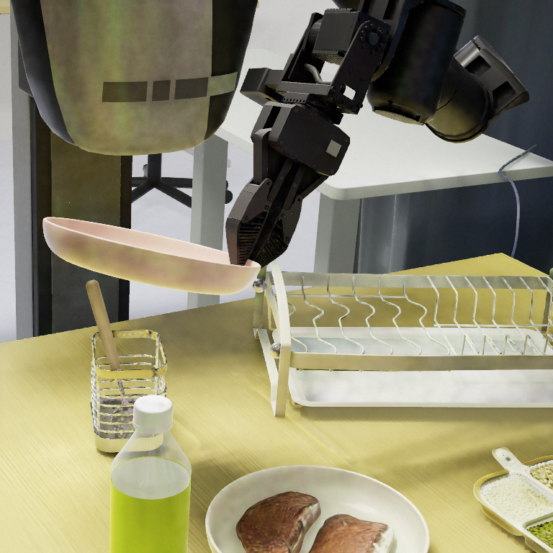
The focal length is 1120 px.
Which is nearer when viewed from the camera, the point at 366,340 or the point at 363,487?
the point at 363,487

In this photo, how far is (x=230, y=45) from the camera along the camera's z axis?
133.8 centimetres

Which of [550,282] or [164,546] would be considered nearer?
[164,546]

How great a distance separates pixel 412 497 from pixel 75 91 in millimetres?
584

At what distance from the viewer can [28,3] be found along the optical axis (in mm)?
1245

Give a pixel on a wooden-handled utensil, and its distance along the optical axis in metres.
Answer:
[99, 303], 1.242 metres

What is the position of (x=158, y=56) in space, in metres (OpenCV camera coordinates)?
(-0.134, -0.250, 1.277)

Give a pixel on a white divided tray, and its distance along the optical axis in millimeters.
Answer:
[511, 460], 1211 millimeters

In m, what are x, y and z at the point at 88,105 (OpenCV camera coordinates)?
(-0.214, -0.195, 1.280)

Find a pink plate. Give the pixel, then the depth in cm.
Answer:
[124, 261], 96.8 cm

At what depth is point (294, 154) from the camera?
109.5cm

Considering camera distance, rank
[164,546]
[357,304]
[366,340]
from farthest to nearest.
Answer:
[357,304], [366,340], [164,546]

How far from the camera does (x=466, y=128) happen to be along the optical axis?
1317mm

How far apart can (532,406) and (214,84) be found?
53.9 centimetres

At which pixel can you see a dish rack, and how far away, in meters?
[536, 284], 1.566 meters

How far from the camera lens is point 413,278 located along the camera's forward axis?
60.59 inches

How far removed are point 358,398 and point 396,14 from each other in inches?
18.27

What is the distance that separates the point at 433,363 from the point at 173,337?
0.371 metres

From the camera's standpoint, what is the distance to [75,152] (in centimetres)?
153.2

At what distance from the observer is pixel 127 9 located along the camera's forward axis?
1.236 m

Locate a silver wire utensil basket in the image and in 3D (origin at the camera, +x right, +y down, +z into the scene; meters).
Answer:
[101, 424], at (-0.194, 0.163, 1.239)

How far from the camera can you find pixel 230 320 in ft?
5.105
